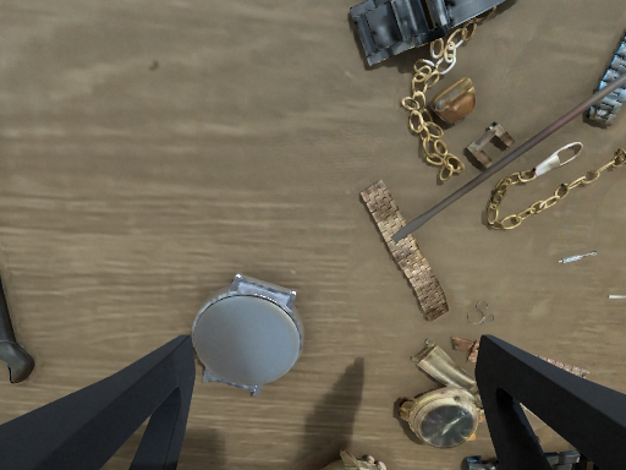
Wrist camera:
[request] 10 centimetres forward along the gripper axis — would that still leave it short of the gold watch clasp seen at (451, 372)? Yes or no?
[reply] No.
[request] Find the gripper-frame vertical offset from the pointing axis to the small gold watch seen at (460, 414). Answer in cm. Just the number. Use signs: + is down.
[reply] 7.6
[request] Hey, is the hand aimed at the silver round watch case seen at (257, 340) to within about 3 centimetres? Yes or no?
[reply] No.
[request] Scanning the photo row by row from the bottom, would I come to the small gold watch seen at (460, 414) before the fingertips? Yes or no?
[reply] Yes.
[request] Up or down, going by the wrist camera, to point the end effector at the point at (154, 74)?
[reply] up
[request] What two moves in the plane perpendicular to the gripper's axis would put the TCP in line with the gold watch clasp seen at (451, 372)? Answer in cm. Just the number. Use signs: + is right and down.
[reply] 5.6, 5.8
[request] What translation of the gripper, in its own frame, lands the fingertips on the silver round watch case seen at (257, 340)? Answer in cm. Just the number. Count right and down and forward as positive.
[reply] -3.0, 3.7, 5.5
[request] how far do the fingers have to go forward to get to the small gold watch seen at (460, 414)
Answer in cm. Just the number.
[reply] 5.3
